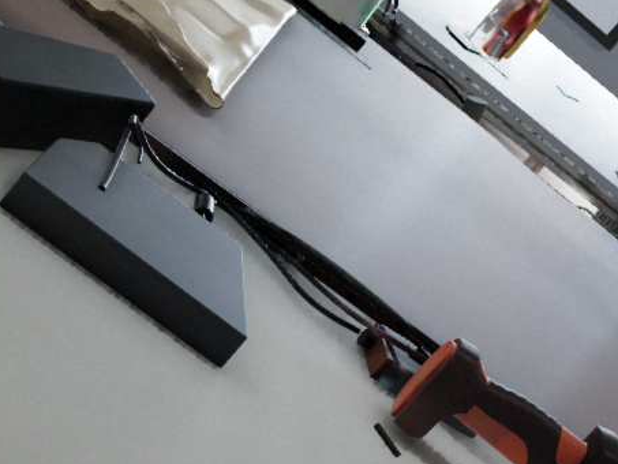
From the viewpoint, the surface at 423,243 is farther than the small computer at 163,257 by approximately 0.56 m.
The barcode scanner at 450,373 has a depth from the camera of 0.99 m.
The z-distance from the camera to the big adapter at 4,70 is 0.90 m.
